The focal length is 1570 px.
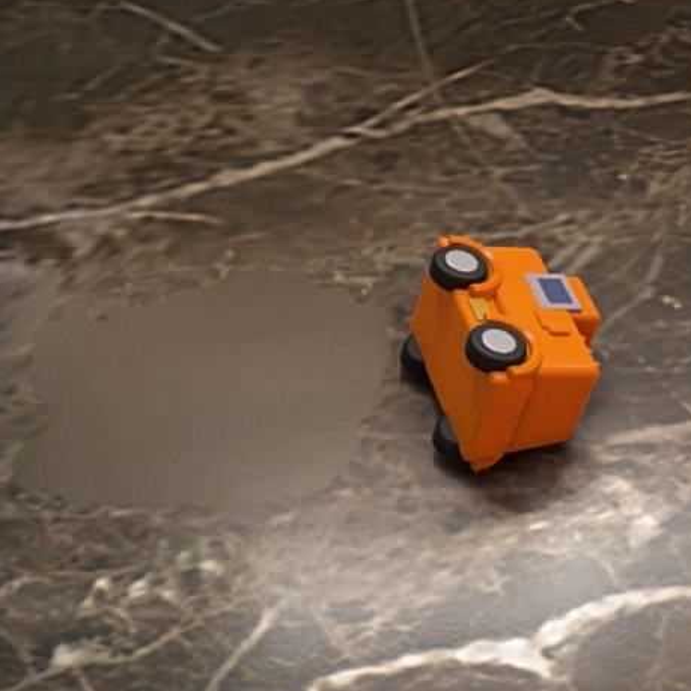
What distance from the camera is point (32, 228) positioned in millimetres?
401

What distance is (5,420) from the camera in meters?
0.35

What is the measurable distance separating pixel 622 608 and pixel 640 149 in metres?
0.14

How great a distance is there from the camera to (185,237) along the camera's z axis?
1.288ft

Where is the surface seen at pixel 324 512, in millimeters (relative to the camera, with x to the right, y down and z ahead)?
(-4, 35, 327)

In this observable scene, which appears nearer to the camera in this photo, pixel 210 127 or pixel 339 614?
pixel 339 614

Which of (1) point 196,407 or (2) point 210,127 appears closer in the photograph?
(1) point 196,407

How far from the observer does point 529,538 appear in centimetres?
31.7

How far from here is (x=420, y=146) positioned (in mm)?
408

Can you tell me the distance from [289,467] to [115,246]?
8.8cm

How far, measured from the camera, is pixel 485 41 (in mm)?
437

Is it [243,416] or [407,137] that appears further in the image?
[407,137]

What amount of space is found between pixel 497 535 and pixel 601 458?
30mm

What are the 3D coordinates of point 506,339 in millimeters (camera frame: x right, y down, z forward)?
(33, -1, 317)

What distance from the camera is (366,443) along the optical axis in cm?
33.9

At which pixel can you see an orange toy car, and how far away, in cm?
(480,309), 32.7 cm

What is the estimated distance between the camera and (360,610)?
1.014 feet
